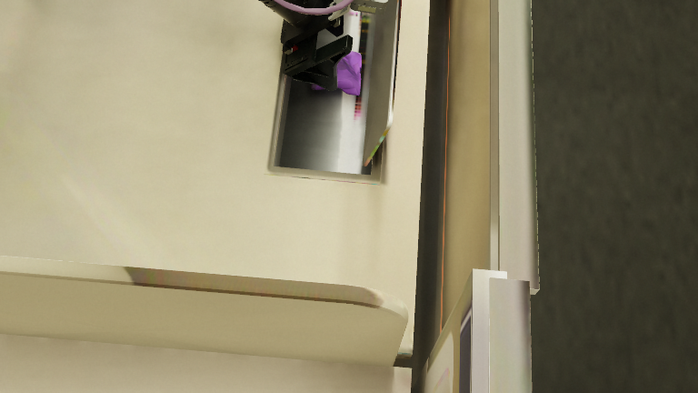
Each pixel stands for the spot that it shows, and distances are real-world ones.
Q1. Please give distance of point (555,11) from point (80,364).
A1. 1.558m.

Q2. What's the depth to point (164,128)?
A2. 0.923m.

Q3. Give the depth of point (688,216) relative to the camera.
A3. 1.714m.

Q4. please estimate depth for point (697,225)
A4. 1.706m.

